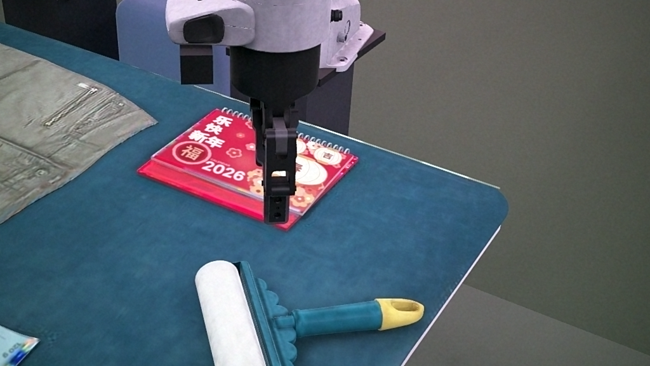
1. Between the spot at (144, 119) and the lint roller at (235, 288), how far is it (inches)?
15.8 in
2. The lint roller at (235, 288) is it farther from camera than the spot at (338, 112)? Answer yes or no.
no
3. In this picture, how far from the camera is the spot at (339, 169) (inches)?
42.8 in
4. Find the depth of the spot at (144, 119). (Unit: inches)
46.1 in
